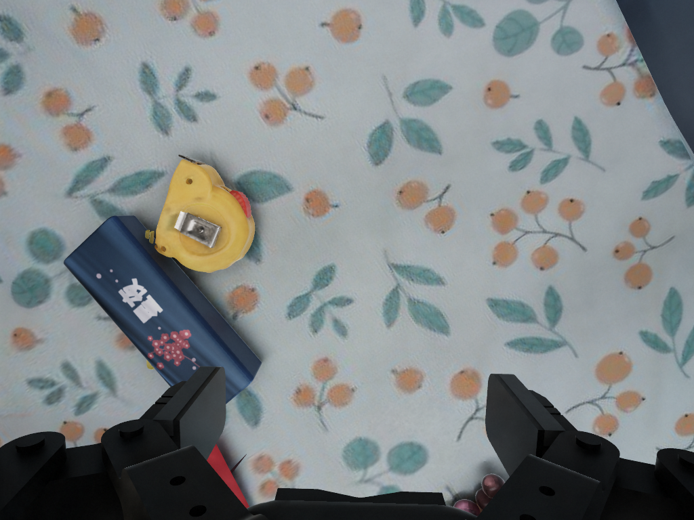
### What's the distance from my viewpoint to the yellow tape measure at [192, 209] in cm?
31.7

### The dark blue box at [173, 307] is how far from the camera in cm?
31.8

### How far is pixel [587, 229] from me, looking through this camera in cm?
34.9

